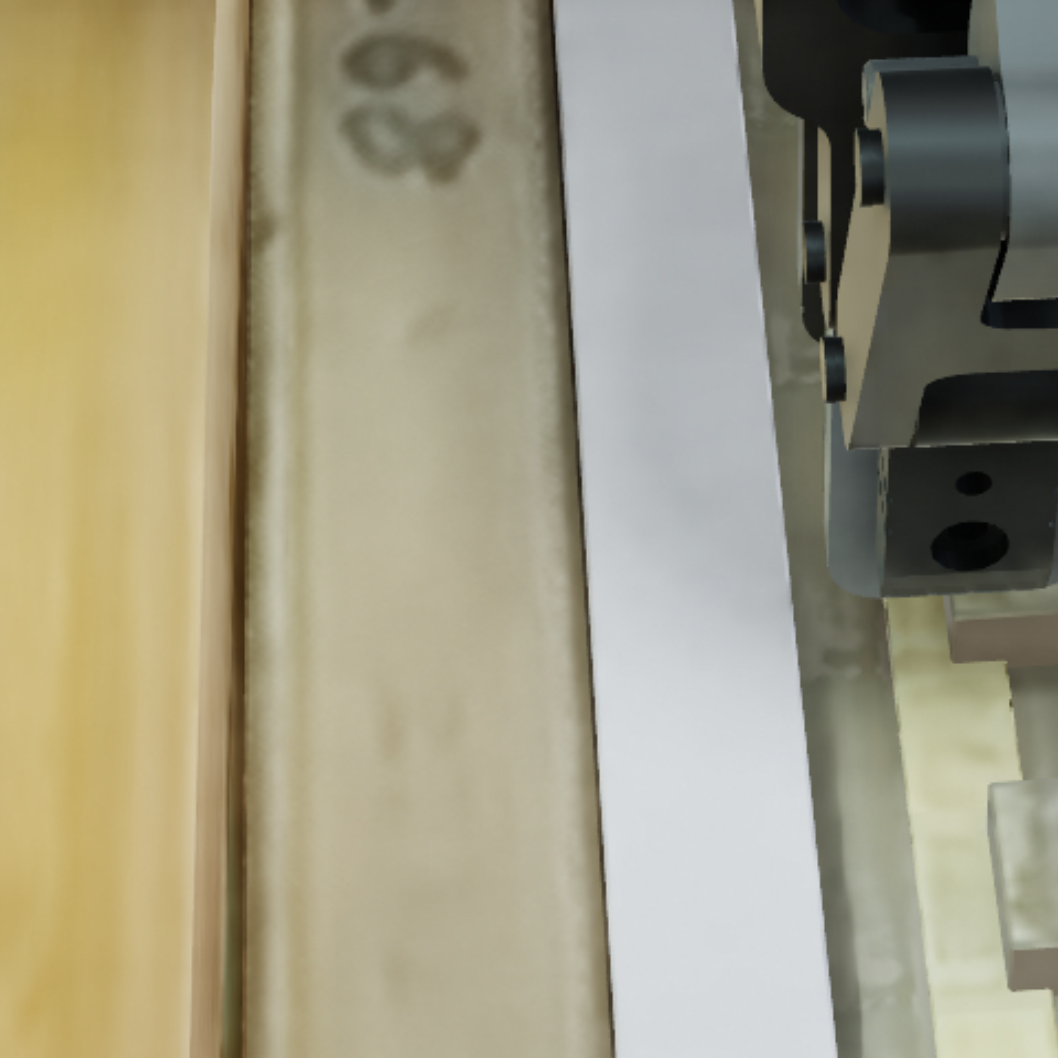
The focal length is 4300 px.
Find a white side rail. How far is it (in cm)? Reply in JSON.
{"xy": [657, 117], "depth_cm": 54.0}
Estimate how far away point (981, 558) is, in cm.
35.7
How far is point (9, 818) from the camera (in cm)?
44.1
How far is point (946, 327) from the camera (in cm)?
28.6
